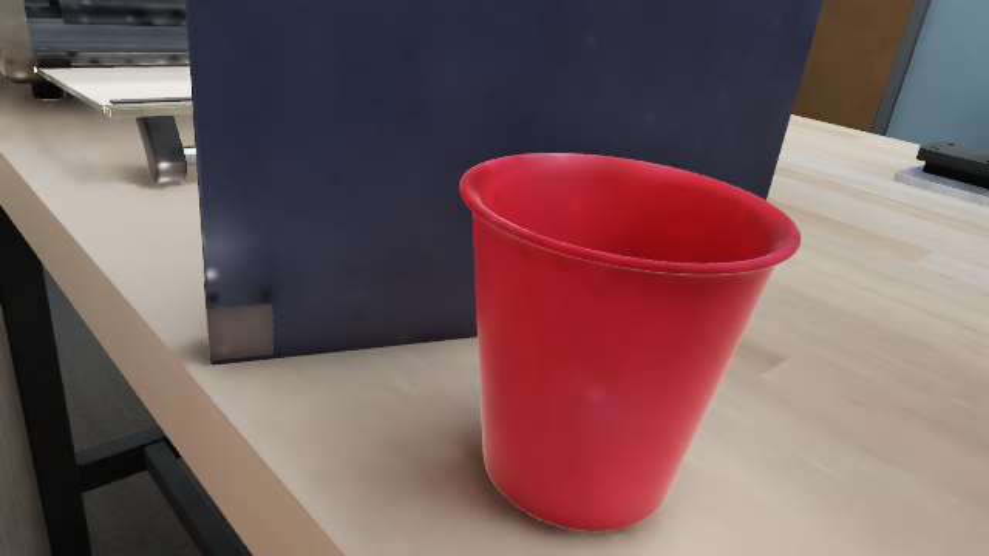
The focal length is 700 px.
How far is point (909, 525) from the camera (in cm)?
19.4
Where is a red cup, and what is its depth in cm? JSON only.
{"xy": [674, 258], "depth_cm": 19.8}
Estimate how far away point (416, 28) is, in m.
0.21
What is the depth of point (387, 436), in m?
0.20
